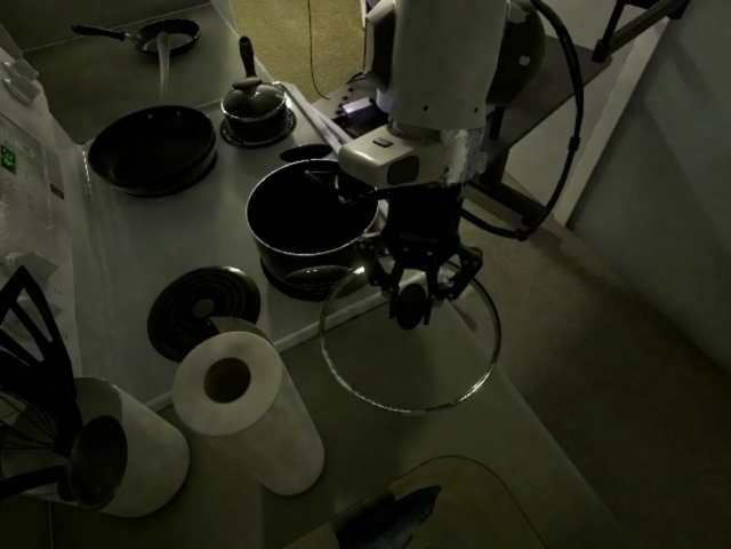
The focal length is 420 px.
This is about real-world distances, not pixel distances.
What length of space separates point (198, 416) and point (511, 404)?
0.446 metres

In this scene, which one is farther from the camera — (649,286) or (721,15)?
(649,286)

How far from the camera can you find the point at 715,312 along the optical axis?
1499 millimetres

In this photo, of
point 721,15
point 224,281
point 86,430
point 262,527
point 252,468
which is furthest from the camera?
point 721,15

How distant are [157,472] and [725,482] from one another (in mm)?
1696

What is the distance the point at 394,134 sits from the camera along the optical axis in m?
0.368

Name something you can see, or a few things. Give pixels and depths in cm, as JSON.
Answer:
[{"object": "black frying pan", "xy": [145, 36], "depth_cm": 130.0}, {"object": "black wide pan", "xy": [163, 157], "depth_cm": 95.6}, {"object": "paper towel roll", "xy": [273, 424], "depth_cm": 35.1}, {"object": "black utensil", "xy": [99, 461], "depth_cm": 34.5}, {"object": "black slotted spatula", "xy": [62, 398], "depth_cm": 42.5}]

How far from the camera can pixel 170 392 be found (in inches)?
25.24

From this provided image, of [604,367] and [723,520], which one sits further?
[604,367]

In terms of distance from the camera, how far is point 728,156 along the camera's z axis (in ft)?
4.145

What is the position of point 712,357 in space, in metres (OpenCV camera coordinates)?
(1.305, 0.312, 1.582)

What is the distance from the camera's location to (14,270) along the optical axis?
0.499 meters

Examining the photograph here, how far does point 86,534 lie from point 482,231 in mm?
1810

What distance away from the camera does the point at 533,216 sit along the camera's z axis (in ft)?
6.233

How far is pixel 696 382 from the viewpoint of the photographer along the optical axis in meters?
1.538

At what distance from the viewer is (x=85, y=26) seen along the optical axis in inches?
48.59

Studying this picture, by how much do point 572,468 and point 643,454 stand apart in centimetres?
113.0

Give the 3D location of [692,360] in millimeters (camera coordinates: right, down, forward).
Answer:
(1235, 326, 1587)
